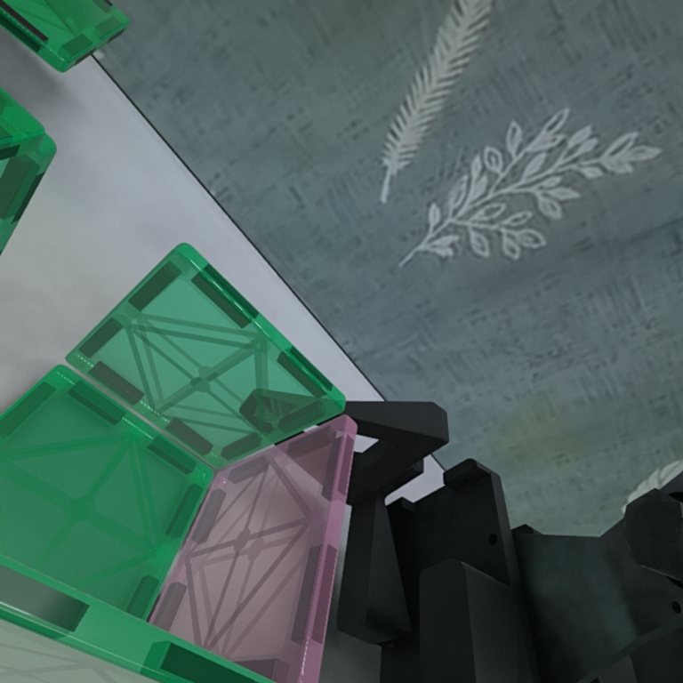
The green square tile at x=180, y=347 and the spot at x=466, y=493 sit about 4.9 inches from each other.
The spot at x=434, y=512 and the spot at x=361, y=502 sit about 1.3 inches from each other.
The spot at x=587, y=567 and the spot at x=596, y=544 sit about 0.3 inches from each other.
